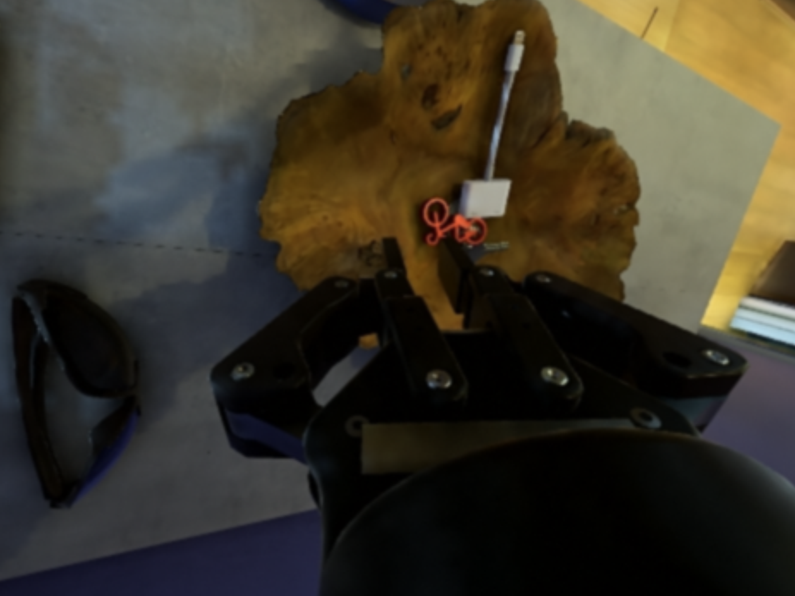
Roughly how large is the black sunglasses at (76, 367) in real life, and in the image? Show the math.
Real size ≈ 11.1 cm
Edges: (69, 287), (89, 490)
Apparent size = √((89 - 69)² + (490 - 287)²) = 204 px
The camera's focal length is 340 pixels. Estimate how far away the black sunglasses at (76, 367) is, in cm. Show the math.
Depth = focal length × real size / apparent size = 340 × 11.1 / 204 = 18.5 cm
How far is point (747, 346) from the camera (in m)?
1.03
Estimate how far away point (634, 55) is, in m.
0.30
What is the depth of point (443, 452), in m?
0.06
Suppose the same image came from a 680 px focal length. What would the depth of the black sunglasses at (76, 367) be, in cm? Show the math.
Depth = focal length × real size / apparent size = 680 × 11.1 / 204 = 37.0 cm
